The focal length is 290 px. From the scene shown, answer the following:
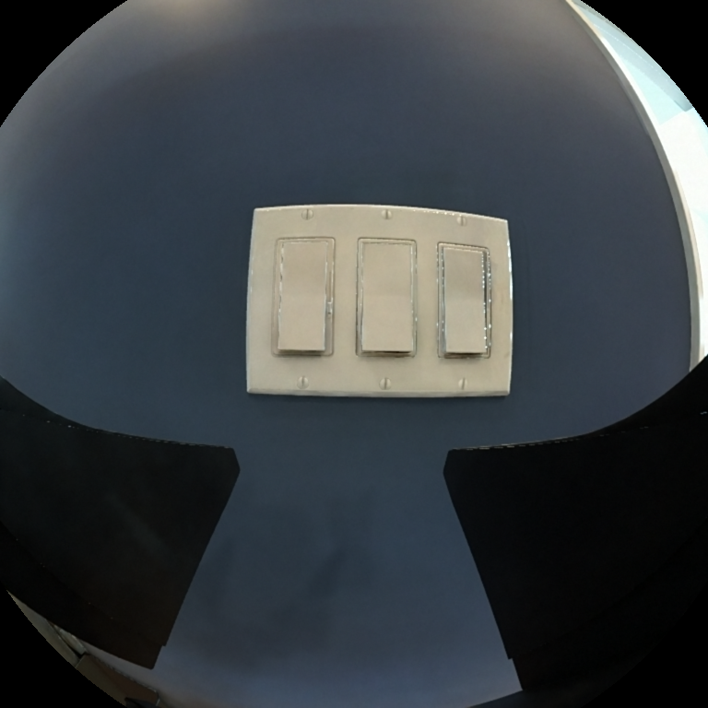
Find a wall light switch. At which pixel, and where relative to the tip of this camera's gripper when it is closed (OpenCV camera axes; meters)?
(350, 229), offset (0.003, -0.108, 0.060)

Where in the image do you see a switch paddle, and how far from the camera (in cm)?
(455,263), 15.3 cm

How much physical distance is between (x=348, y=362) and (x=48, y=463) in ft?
0.468

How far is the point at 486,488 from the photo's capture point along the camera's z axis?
0.062 metres

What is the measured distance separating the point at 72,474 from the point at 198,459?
1.64 inches

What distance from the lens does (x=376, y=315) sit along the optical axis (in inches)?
6.09

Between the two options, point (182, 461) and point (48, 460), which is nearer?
point (48, 460)

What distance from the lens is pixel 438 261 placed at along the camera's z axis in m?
0.156

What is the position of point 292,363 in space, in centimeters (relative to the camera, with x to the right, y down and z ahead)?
(-3.4, 0.5, 15.9)

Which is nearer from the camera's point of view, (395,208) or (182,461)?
(182,461)

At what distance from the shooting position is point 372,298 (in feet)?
0.510

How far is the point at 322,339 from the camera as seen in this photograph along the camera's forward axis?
154 mm

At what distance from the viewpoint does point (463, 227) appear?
154 millimetres

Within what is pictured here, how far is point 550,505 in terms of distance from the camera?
0.037m

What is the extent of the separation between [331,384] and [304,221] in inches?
3.74

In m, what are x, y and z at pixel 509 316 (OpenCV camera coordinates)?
(0.094, -0.023, 0.157)

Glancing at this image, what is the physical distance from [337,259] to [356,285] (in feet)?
0.059

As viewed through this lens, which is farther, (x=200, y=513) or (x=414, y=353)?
(x=414, y=353)

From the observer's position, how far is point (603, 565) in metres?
0.022
